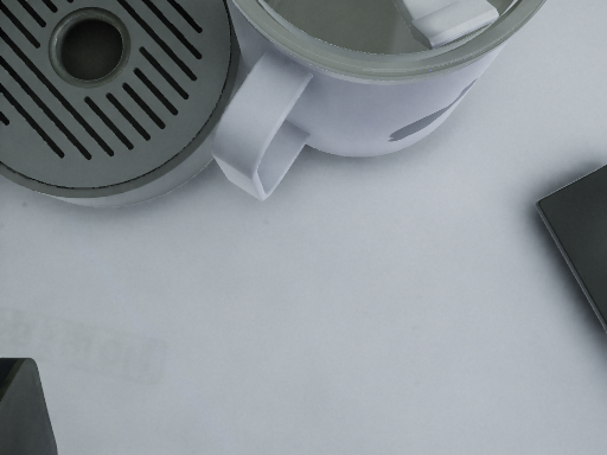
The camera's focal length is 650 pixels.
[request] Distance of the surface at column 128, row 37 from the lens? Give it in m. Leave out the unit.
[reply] 0.227
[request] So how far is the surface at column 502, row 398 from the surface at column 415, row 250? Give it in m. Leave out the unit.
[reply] 0.064
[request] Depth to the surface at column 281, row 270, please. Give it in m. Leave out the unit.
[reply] 0.249
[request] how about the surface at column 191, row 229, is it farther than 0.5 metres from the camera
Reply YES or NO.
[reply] NO
